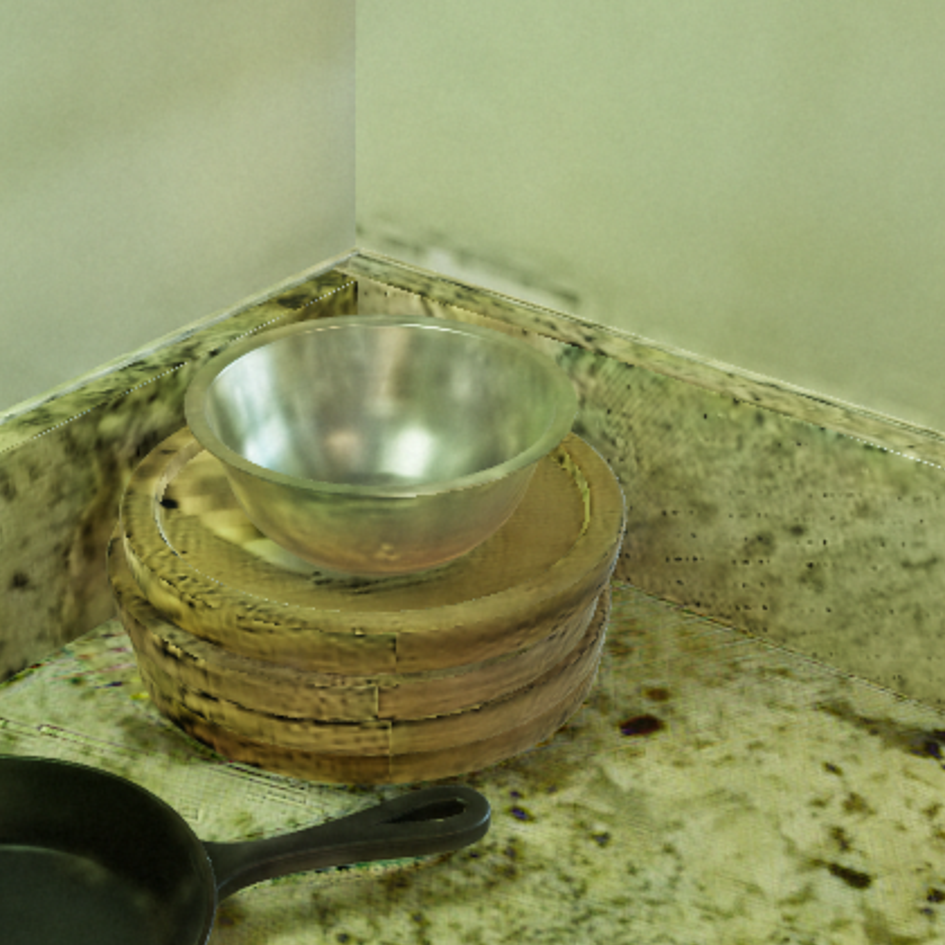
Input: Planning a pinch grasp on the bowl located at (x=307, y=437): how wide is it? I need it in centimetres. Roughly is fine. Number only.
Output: 12
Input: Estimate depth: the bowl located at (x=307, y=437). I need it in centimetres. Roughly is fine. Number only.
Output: 73
